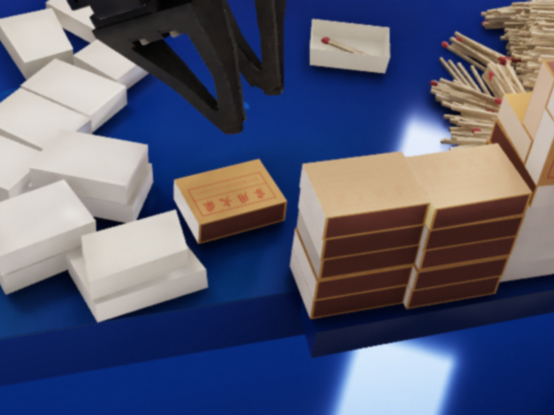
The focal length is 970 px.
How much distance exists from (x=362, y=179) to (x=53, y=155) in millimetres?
166

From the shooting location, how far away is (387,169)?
446 mm

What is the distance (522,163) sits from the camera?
459 mm

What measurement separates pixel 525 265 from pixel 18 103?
293 millimetres

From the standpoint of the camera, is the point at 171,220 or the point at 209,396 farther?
the point at 209,396

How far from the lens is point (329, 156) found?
1.842 feet

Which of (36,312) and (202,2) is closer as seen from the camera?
(202,2)

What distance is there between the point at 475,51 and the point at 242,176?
0.21 meters

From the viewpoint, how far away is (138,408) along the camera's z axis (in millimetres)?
1115

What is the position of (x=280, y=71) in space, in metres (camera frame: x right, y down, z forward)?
(0.002, -0.071, 0.505)

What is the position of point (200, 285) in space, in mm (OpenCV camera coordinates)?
(-38, 39, 478)

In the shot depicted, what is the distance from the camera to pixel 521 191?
443mm

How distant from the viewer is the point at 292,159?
1.826 ft

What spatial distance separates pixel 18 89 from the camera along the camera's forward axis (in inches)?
22.07

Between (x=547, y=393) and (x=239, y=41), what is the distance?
814 mm

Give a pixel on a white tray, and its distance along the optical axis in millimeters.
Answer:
(84, 99), 559 millimeters

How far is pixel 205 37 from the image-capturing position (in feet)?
1.44

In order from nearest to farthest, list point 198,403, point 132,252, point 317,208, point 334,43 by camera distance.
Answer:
point 317,208 < point 132,252 < point 334,43 < point 198,403
